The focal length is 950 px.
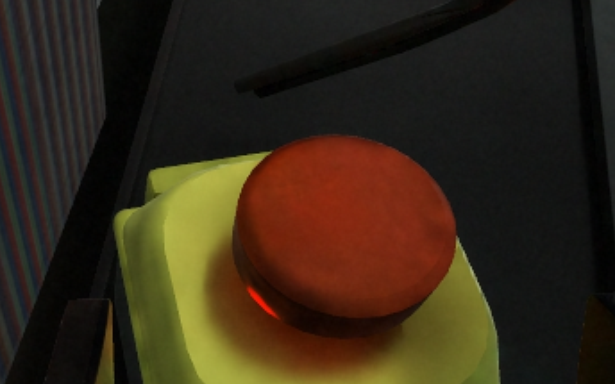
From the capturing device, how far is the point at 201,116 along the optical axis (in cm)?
32.4

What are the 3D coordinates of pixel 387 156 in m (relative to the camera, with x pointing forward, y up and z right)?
(0.198, 0.007, 0.016)

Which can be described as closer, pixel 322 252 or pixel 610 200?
pixel 322 252

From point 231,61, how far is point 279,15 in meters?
0.031

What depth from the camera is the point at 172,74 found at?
33.4cm

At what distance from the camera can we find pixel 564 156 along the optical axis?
331 mm

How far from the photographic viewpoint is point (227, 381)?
192 millimetres

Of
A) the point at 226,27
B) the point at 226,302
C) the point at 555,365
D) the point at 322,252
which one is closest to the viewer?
the point at 322,252

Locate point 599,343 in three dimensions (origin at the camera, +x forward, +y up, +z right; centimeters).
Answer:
(16.1, -2.5, 4.7)

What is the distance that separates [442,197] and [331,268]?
3.0 centimetres

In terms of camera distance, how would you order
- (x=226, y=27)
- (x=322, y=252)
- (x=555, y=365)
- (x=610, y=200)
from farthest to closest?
(x=226, y=27), (x=610, y=200), (x=555, y=365), (x=322, y=252)

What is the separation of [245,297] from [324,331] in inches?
1.01

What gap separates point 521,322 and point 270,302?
12.8cm

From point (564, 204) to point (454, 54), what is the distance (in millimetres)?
71

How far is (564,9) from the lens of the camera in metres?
0.375

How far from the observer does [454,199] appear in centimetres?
31.5

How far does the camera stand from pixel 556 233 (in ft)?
1.023

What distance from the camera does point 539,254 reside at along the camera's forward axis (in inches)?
12.05

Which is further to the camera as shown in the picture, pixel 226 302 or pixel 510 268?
pixel 510 268

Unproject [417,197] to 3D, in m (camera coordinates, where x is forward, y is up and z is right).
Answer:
(0.193, -0.001, 0.022)

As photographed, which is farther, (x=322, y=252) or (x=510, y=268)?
(x=510, y=268)

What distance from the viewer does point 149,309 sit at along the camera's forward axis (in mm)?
214

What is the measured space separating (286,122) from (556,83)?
0.330 feet
